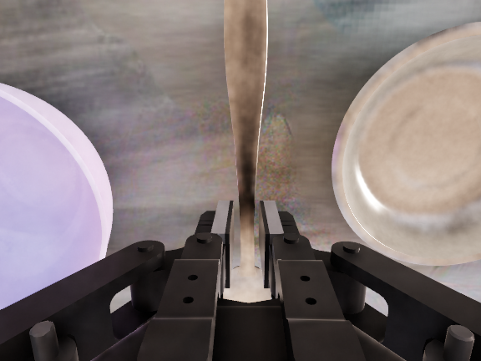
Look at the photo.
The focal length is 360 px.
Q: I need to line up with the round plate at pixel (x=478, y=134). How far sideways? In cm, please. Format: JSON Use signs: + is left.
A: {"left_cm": -15.0}
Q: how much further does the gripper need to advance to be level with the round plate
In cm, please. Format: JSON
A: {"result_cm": 8.8}
